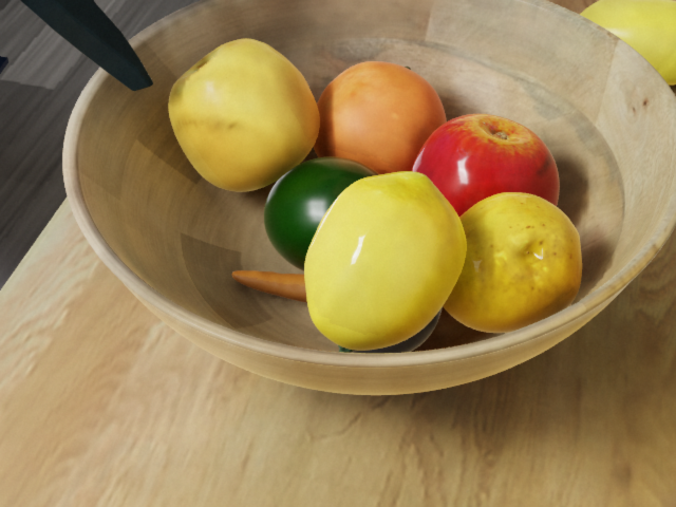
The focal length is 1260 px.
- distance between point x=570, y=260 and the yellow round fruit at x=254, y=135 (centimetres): 18
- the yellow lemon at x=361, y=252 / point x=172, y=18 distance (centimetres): 24
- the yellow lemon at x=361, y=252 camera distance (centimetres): 55
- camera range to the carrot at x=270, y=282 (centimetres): 67
